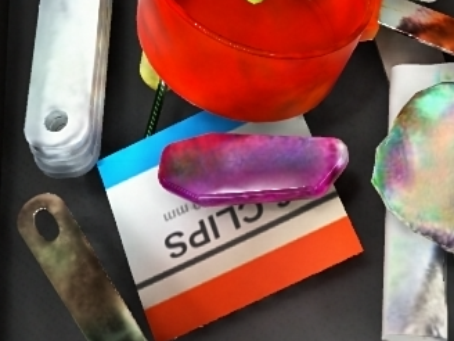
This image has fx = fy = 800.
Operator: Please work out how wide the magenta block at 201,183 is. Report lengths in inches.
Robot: That'd be about 0.8 in.
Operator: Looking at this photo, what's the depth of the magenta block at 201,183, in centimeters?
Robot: Around 24.4 cm.
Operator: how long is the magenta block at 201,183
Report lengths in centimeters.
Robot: About 5.7 cm.
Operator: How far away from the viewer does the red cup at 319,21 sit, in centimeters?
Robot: It's 28.4 cm away.
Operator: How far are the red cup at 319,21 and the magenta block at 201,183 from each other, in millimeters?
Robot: 81 mm or so.
